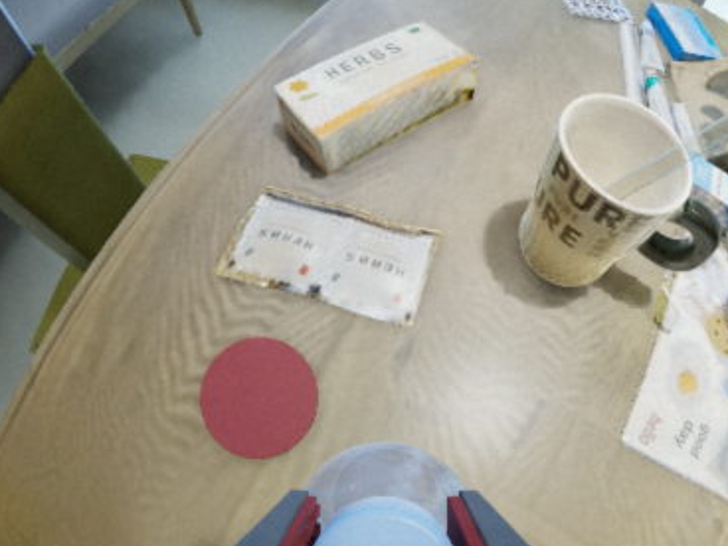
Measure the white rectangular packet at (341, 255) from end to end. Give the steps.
Physical size ≈ 15.6 cm
Edges: (237, 227), (425, 279)
Size in pixels = √((425 - 237)² + (279 - 227)²) = 195 px
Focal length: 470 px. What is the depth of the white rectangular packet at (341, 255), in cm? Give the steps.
Depth = focal length · physical size / size in pixels = 470 · 15.6 / 195 = 37.6 cm
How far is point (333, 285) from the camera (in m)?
0.345
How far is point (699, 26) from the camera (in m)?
0.440
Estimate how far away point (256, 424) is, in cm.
31.3
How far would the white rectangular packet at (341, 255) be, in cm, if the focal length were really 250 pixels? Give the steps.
Depth = focal length · physical size / size in pixels = 250 · 15.6 / 195 = 20.0 cm
